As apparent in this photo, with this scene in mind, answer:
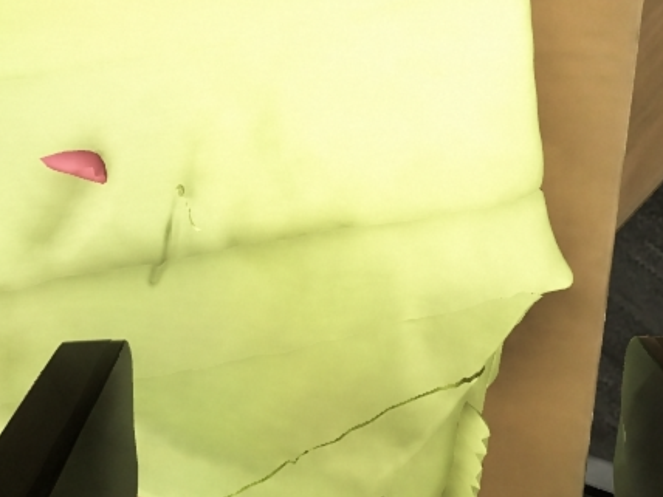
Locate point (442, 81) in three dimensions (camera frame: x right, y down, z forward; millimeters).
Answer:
(26, -39, 197)

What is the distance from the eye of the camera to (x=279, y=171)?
21.2 cm

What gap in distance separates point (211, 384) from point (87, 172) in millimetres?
60

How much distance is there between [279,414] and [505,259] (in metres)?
0.070

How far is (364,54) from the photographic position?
0.195m

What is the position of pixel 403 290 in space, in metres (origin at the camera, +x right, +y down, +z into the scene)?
(0.019, 0.011, 0.221)

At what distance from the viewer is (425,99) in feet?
0.654

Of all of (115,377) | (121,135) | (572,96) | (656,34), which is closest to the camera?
(115,377)

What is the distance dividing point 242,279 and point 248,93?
1.97 inches

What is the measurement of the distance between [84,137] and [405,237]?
3.30 inches

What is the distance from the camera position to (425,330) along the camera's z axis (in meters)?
0.217

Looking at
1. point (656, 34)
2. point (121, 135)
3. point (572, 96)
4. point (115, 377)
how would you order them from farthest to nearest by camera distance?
1. point (656, 34)
2. point (572, 96)
3. point (121, 135)
4. point (115, 377)

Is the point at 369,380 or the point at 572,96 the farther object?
the point at 572,96

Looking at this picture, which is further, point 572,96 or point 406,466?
point 572,96

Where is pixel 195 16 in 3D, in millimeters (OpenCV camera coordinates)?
(-31, -53, 193)

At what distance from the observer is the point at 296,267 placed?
0.226 m

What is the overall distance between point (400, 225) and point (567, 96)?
0.077m

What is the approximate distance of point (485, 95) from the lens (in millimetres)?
198

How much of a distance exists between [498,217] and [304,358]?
6.1 centimetres

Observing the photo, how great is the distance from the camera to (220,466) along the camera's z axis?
201 mm

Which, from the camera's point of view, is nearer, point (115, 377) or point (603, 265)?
point (115, 377)

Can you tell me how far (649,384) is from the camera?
0.089m

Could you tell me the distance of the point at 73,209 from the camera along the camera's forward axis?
22.1 centimetres
